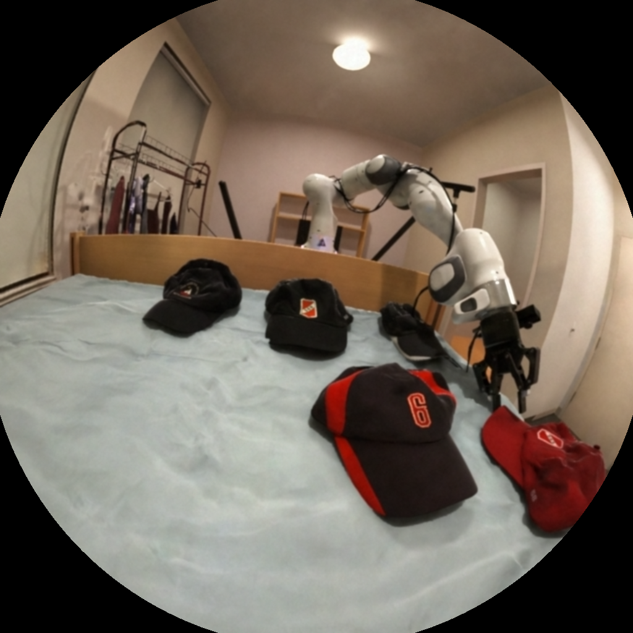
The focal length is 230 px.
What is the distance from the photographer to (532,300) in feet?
3.566

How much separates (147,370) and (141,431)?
0.127m

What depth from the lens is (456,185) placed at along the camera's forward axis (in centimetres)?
73.4

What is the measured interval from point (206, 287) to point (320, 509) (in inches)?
18.12

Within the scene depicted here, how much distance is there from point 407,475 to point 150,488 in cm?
23.0

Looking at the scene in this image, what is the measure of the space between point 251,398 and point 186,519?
0.191m

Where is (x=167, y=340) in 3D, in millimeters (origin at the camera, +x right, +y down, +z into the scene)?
(-266, 42, 345)

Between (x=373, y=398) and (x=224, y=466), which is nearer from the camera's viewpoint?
(x=224, y=466)

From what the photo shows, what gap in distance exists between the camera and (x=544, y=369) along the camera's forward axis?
1.051 metres

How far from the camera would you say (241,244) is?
0.645 meters

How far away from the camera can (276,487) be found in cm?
16.8

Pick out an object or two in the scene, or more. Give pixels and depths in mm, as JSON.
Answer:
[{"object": "black cap", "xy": [219, 290], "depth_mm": 457}, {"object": "red cap", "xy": [514, 450], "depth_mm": 196}, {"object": "clothes rack", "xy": [131, 204], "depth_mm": 910}]

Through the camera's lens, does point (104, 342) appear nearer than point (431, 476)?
No

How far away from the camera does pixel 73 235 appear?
0.534 meters

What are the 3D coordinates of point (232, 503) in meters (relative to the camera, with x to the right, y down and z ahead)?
(-0.073, 0.162, 0.142)

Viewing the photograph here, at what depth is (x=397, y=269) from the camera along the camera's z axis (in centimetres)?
69.8

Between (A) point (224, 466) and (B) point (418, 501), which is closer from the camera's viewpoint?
(B) point (418, 501)

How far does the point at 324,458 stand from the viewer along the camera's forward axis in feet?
0.706
